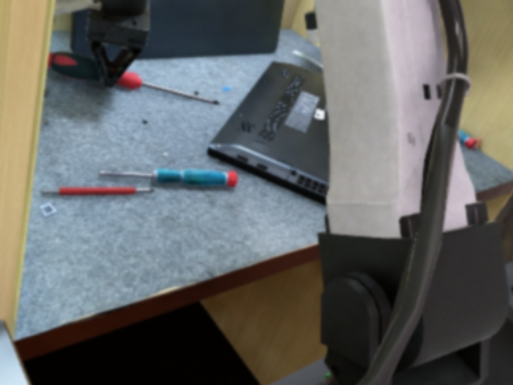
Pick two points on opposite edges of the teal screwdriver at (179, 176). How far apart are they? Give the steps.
Physical size: about 13.4 cm
Edges: (98, 174), (237, 179)
Apparent size = sqrt((237 - 98)^2 + (179 - 174)^2) = 139 px
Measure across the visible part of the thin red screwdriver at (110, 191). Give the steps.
Physical size: about 10.1 cm
Edges: (39, 191), (153, 191)
Apparent size = 153 - 39 = 114 px
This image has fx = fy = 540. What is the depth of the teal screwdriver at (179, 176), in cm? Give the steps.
Depth = focal length * physical size / apparent size = 540 * 13.4 / 139 = 52.1 cm
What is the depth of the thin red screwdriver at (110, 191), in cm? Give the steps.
Depth = focal length * physical size / apparent size = 540 * 10.1 / 114 = 47.8 cm
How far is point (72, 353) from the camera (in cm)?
117.7
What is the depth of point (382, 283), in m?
0.26
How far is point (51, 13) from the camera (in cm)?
23.0
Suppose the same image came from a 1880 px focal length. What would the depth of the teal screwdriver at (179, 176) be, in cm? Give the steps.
Depth = focal length * physical size / apparent size = 1880 * 13.4 / 139 = 181.2 cm
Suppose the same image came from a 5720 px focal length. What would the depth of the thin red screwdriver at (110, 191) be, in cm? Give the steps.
Depth = focal length * physical size / apparent size = 5720 * 10.1 / 114 = 506.8 cm
